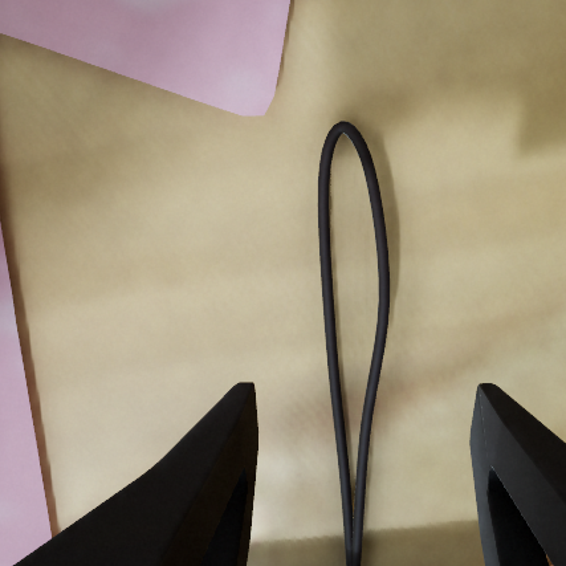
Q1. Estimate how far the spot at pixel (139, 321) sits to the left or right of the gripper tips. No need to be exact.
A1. left by 2 in

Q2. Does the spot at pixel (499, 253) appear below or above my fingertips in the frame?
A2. above

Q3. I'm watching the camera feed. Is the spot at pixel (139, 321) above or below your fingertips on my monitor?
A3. above

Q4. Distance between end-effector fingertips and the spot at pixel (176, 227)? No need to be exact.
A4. 3 in

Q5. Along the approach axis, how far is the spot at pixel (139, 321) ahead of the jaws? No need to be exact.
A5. 2 in

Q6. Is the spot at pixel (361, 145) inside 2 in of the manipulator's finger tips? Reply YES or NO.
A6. NO

